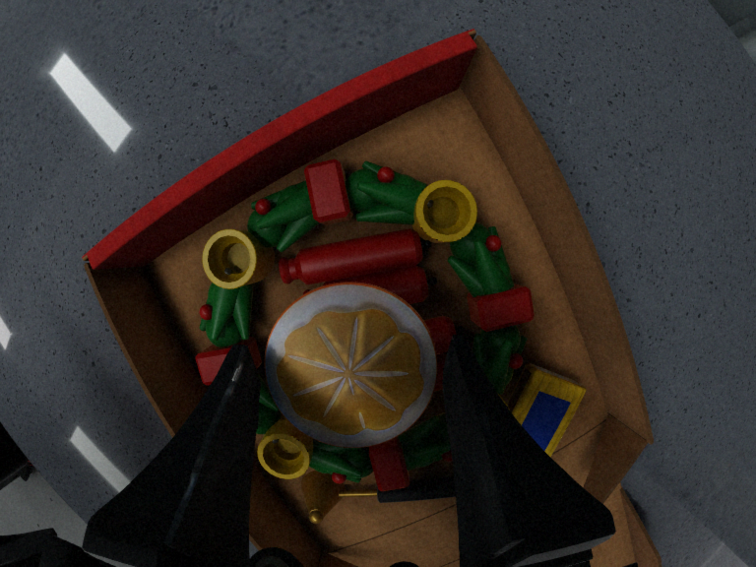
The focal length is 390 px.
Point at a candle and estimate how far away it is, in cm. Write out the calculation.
Pixel: (311, 263)
Edge pixels: (279, 271), (431, 243)
Span in the image = √((431 - 279)² + (271 - 243)²) = 155 px
True span ≈ 6.5 cm
Depth = focal length · true span / span in the image = 390 · 6.5 / 155 = 16.4 cm
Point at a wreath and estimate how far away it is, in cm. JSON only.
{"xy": [444, 203], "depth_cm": 15.9}
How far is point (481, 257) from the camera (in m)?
0.150
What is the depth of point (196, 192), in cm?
13.2
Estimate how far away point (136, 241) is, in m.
0.139
